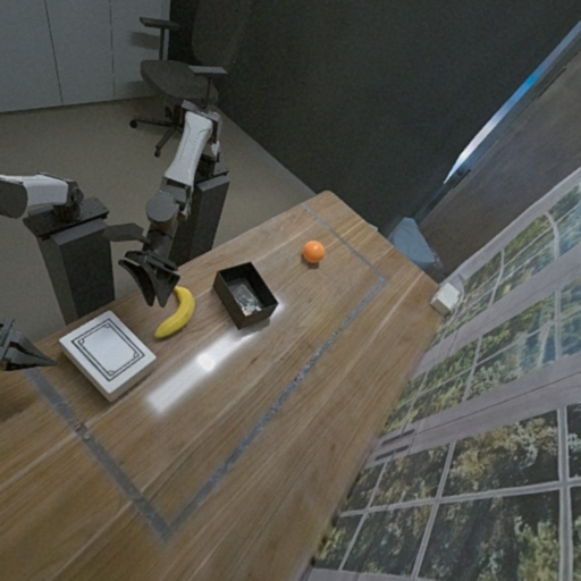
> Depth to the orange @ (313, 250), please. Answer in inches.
43.9 inches
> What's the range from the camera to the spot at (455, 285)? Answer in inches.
54.6 inches
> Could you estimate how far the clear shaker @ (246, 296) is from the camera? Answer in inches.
36.4 inches
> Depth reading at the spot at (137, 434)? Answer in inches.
26.8 inches
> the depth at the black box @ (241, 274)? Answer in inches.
39.0 inches
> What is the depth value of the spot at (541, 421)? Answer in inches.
18.2 inches
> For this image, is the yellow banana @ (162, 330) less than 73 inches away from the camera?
yes
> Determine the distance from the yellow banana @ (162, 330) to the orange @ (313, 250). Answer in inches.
22.1 inches
